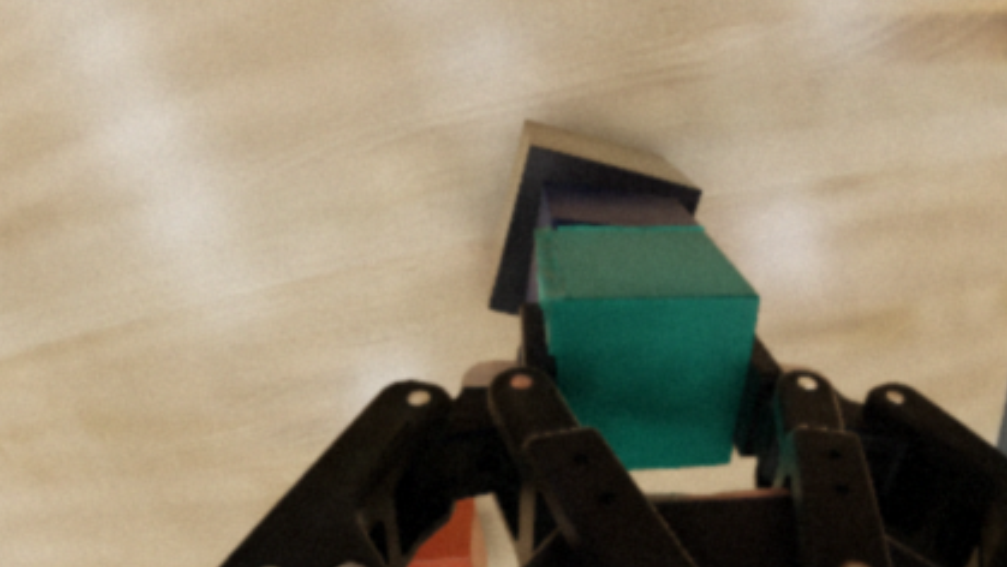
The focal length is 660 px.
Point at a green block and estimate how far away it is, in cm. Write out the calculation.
Pixel: (633, 323)
Endpoints: (547, 348), (752, 348)
Size in pixels = 752 - 547 = 205 px
True size ≈ 4.4 cm
Depth = focal length * true size / size in pixels = 660 * 4.4 / 205 = 14.2 cm
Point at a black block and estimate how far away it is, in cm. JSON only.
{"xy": [517, 222], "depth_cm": 23.8}
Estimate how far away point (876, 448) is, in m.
0.116
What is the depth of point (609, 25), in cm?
26.9
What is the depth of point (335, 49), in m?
0.273
